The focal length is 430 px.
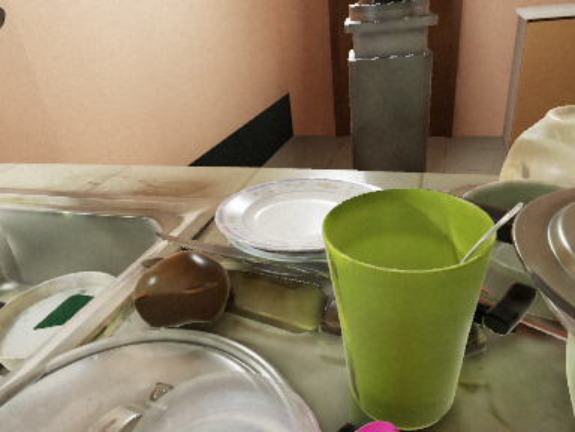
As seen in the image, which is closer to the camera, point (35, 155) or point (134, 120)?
point (35, 155)

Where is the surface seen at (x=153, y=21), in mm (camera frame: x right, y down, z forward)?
(-600, -868, 1903)

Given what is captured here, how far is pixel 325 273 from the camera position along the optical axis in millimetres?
376

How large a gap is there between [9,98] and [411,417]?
58.36 inches

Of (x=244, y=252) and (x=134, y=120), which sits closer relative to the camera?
(x=244, y=252)

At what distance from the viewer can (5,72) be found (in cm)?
128.8

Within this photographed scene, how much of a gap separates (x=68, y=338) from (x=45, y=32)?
1.40 meters

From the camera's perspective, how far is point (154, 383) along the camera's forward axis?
297 mm

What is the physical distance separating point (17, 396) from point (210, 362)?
0.439 feet

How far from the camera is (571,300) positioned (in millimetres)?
173

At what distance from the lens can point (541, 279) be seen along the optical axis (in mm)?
186

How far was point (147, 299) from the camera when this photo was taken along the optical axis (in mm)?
358

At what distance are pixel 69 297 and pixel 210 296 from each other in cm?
34.9

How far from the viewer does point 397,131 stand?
0.78 meters

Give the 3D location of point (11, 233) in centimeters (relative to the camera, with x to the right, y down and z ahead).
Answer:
(-44.9, 2.8, 69.1)

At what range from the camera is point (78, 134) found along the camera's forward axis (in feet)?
5.12

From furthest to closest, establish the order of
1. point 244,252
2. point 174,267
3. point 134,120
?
1. point 134,120
2. point 244,252
3. point 174,267
